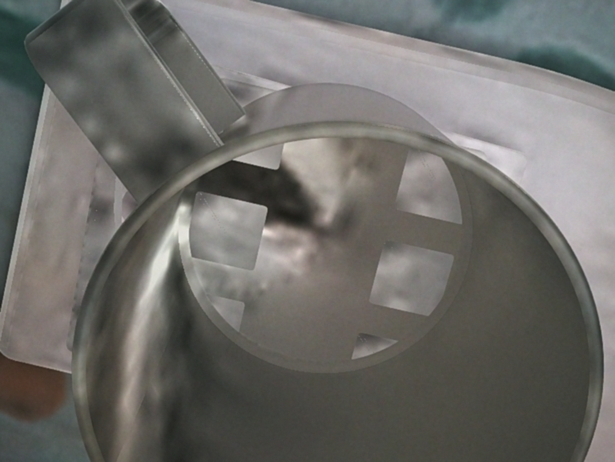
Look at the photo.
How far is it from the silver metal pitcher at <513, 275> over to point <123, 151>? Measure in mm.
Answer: Roughly 74 mm in a straight line.
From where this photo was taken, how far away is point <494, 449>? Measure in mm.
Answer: Around 109 mm.
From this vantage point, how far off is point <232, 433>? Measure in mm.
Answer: I'd say 130 mm.
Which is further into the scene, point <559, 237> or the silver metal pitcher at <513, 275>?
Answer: The farther one is the silver metal pitcher at <513, 275>.
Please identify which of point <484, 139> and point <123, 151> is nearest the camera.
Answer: point <123, 151>
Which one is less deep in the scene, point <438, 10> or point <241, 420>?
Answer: Point <241, 420> is closer.
